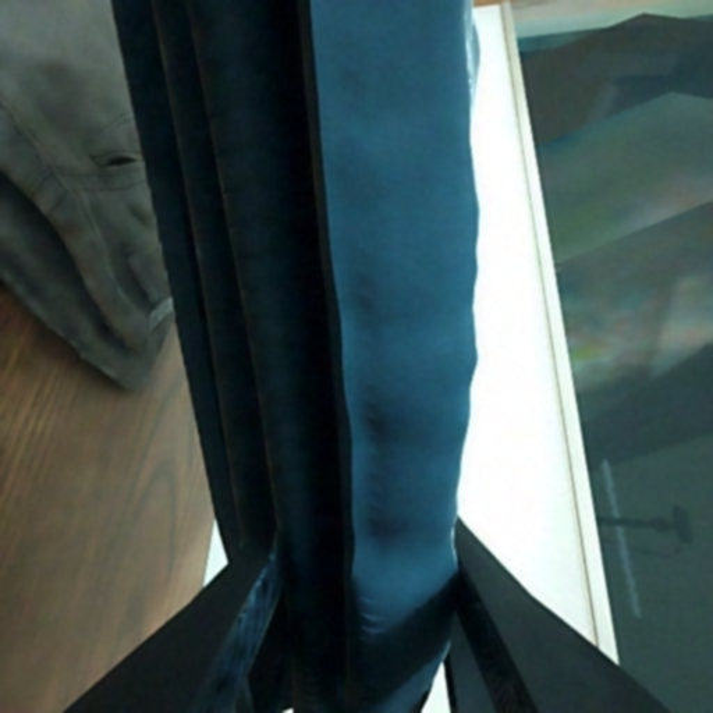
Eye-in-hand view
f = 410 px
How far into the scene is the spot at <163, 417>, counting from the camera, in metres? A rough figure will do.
The depth is 0.35 m.
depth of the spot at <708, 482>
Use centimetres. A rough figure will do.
It's roughly 41 cm from the lens.
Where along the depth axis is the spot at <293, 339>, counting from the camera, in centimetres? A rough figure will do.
It's about 6 cm away.
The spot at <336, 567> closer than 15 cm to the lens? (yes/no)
Yes
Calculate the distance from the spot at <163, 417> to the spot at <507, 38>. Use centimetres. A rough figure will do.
Close to 77 cm.
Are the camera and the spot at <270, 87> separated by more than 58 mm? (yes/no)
No
